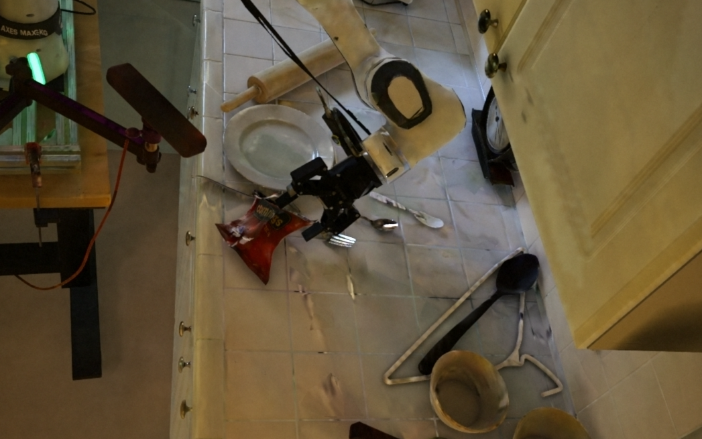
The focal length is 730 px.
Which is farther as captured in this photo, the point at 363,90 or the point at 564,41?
the point at 363,90

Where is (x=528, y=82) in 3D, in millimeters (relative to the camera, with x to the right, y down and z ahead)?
(202, -156, 823)

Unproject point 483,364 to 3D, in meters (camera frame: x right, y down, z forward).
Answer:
(0.216, 0.237, 1.175)

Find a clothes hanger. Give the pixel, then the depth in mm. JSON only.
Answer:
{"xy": [417, 343], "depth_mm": 1216}

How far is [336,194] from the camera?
1215 millimetres

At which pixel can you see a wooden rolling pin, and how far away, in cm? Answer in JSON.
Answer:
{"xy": [278, 76], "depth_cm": 143.1}

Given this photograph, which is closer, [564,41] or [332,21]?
[564,41]

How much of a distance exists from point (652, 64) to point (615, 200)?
12.4 cm

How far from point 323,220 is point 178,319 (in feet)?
2.467

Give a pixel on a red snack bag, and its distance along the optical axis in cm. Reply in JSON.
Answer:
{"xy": [251, 246], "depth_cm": 119.4}

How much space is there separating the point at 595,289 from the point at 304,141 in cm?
83.2

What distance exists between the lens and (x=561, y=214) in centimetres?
73.7

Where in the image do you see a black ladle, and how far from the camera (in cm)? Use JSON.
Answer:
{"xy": [519, 274], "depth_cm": 135.9}

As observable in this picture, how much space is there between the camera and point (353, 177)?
3.897 ft

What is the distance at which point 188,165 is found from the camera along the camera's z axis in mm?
1872

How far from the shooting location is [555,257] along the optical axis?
0.742m

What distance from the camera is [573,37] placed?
2.405 ft

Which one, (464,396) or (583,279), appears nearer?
(583,279)

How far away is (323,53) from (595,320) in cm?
98.3

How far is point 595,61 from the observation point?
0.695m

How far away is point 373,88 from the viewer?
45.48 inches
